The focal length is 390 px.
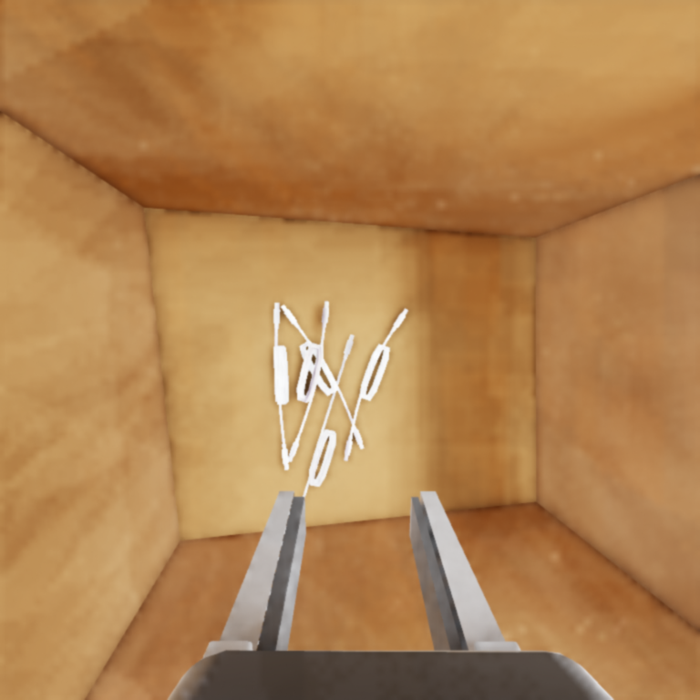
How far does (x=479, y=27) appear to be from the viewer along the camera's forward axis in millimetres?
163

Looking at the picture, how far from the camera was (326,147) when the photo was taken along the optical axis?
0.28m

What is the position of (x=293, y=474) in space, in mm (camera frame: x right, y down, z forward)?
(-75, 163, 507)

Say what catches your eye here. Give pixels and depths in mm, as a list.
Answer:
- white hank [324,437]: 491 mm

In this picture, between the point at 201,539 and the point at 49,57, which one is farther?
the point at 201,539

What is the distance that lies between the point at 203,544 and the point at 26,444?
0.30 metres

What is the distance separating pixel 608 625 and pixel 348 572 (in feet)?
0.78

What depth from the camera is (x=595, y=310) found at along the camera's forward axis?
16.20 inches

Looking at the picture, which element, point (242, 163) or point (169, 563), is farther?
point (169, 563)

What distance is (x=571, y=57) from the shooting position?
0.583 ft

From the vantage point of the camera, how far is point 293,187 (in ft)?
1.21

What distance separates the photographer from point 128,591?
0.36 meters

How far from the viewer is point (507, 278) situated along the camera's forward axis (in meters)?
0.52

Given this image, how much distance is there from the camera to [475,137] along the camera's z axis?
0.26m

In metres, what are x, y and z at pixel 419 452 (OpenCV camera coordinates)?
(0.094, 0.139, 0.521)

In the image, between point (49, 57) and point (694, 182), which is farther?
point (694, 182)

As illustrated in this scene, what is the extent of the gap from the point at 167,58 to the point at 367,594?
44.2 centimetres

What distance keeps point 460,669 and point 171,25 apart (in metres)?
0.23
